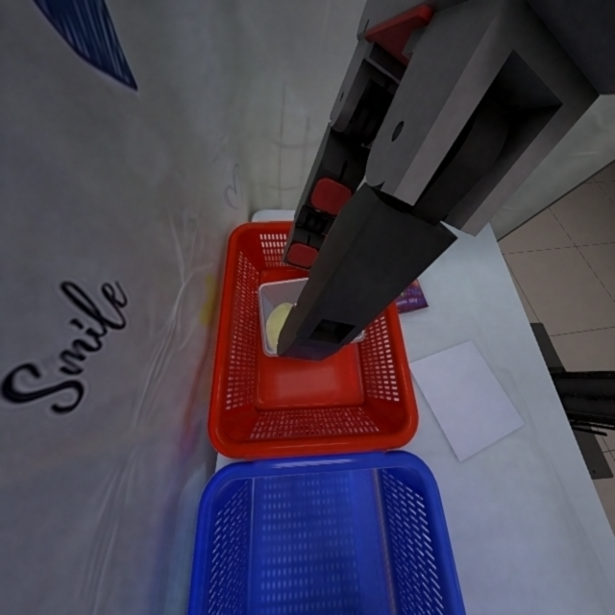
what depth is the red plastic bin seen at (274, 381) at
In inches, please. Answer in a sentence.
It's roughly 14.0 in from the lens.
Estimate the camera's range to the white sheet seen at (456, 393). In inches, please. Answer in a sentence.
Its depth is about 14.3 in.
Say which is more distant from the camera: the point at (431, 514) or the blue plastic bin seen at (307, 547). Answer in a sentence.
The blue plastic bin seen at (307, 547) is farther.
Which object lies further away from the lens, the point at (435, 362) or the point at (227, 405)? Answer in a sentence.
My answer is the point at (435, 362).
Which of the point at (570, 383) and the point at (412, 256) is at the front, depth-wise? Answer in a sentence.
The nearer one is the point at (412, 256).
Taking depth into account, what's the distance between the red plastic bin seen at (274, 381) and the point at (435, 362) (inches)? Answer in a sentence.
I get 12.3 in.
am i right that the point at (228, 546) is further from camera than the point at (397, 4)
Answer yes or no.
Yes.
